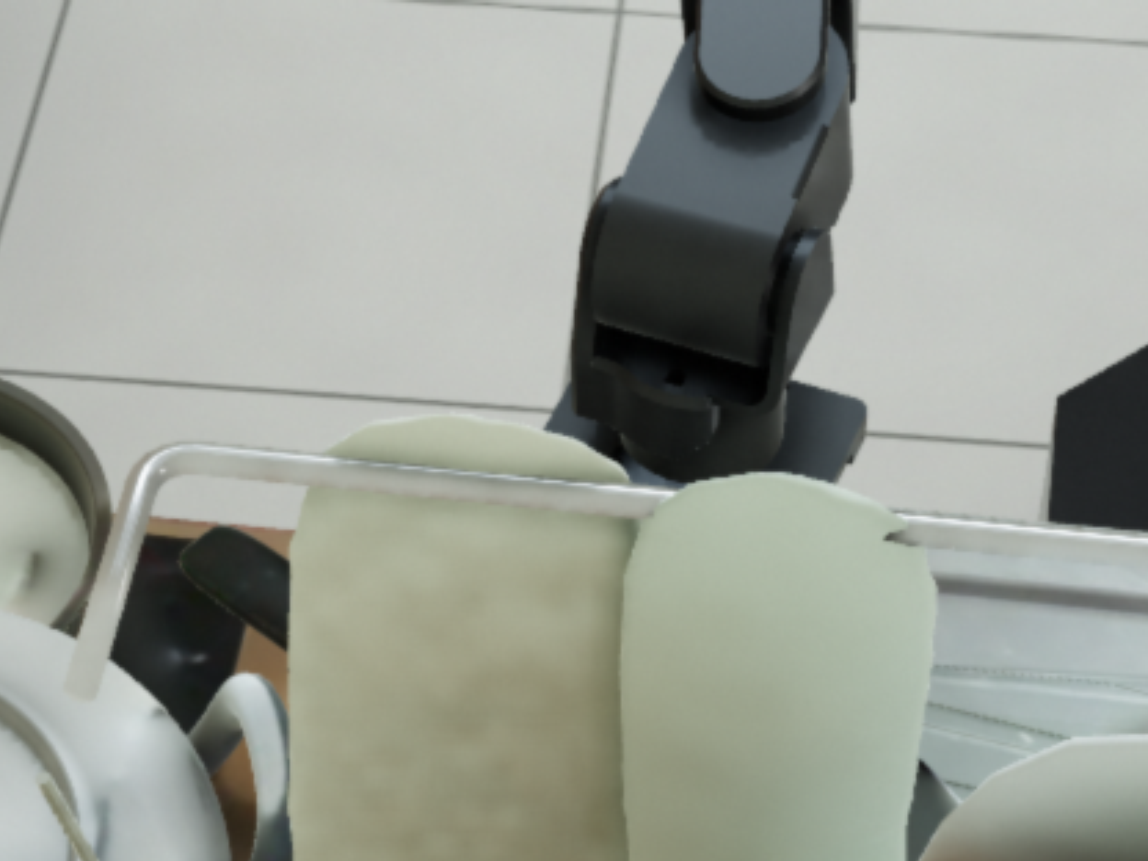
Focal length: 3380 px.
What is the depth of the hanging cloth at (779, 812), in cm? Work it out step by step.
True size ~ 8.1 cm
Opposite edges: (624, 803), (907, 820)
Size in pixels = sqrt((907 - 624)**2 + (820 - 803)**2) = 284 px
Depth = focal length * true size / size in pixels = 3380 * 8.1 / 284 = 96.4 cm
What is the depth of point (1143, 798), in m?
0.83
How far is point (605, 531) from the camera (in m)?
0.89
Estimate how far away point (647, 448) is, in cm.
114.1
